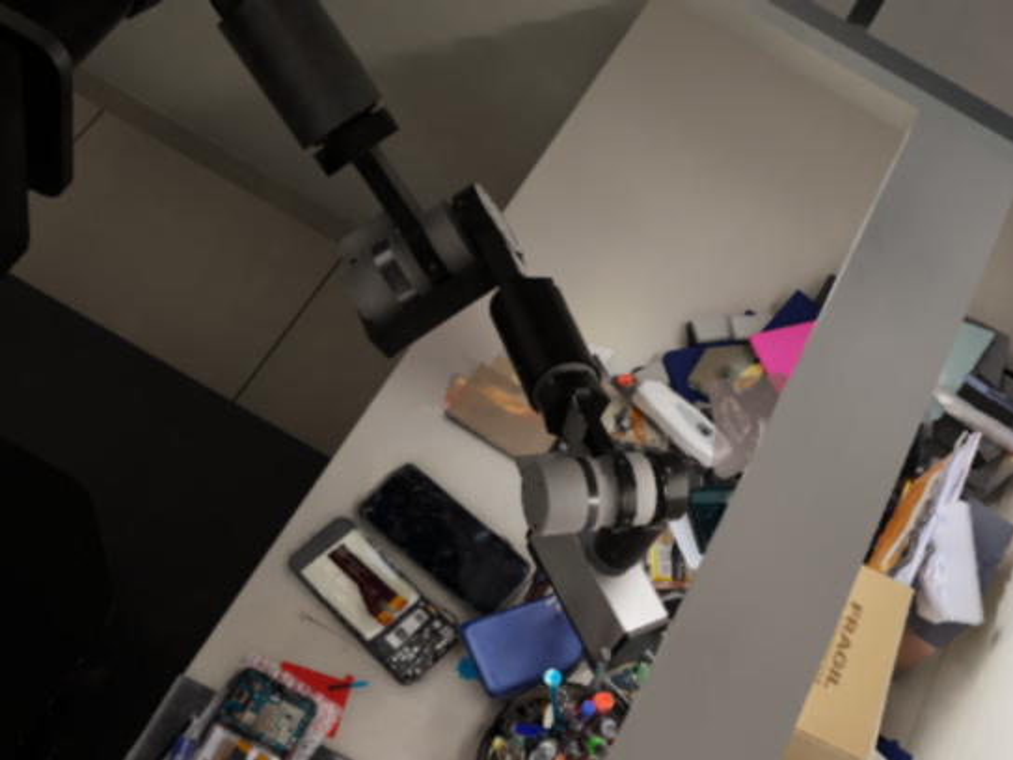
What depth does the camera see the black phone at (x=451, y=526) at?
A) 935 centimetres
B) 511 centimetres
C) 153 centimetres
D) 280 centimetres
C)
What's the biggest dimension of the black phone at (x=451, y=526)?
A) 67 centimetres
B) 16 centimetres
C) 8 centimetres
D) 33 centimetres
B)
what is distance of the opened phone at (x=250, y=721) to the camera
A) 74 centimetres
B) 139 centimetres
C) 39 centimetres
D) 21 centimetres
B)
